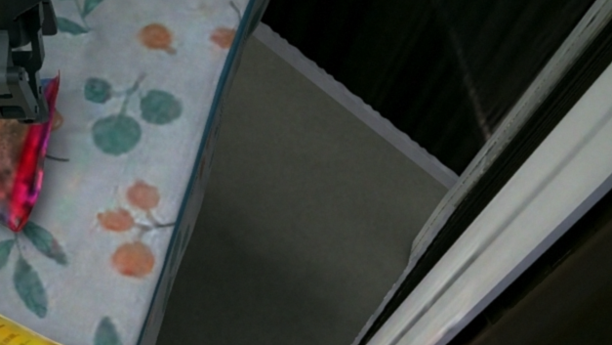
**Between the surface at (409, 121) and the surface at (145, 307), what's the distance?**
72.9 cm

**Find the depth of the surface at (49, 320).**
87.5 cm

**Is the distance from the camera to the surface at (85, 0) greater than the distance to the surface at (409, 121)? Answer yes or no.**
No

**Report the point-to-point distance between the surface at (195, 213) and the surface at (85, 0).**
19.2 cm

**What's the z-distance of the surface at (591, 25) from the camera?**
120.1 cm

